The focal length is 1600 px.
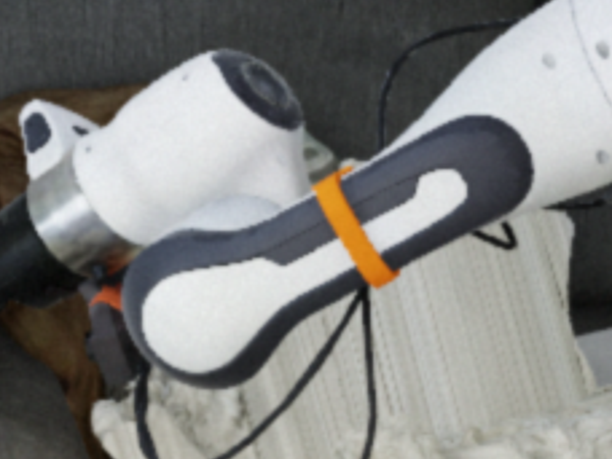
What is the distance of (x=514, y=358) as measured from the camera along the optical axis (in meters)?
1.464

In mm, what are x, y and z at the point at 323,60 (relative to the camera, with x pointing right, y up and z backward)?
(16, 164, -1582)

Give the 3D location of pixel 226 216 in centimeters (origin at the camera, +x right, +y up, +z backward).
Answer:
(-4.9, 0.8, -98.7)

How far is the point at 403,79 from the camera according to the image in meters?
1.628

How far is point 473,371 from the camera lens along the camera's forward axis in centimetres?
143.3

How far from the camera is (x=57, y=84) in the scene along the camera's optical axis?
4.876ft

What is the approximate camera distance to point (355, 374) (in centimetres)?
135.7

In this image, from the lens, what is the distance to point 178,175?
1007 mm

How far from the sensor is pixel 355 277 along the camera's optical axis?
923mm

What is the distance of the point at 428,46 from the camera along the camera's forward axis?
5.395ft

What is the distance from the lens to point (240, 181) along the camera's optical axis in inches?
40.12

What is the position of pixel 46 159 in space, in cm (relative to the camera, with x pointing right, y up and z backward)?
(-17.2, 4.7, -106.3)
